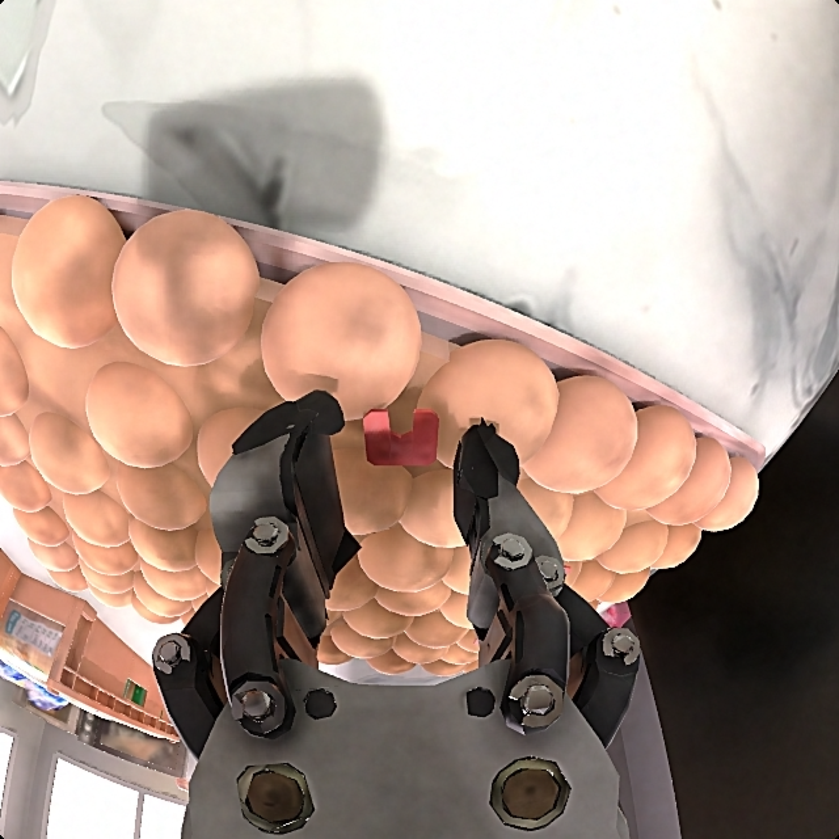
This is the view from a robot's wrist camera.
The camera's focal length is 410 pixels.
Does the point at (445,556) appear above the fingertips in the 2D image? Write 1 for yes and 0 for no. 0
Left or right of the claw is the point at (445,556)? right
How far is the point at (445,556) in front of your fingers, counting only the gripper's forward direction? 8 millimeters
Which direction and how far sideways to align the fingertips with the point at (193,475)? left by 93 millimeters
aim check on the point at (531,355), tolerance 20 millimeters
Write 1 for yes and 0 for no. 0
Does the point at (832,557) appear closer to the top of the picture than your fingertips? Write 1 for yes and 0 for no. 0
